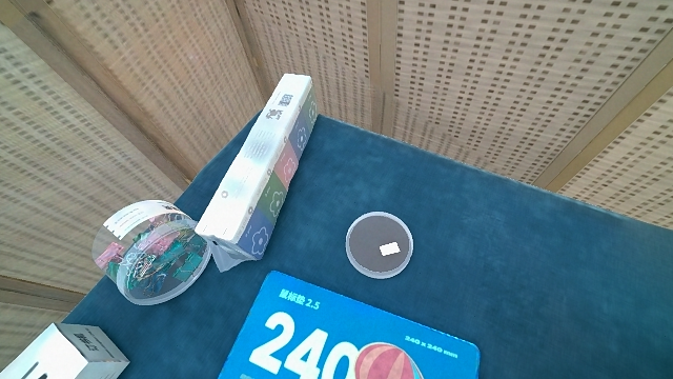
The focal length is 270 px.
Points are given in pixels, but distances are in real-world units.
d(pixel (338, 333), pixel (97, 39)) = 65 cm
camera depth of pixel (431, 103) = 73 cm
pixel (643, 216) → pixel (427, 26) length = 77 cm
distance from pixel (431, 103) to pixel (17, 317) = 124 cm
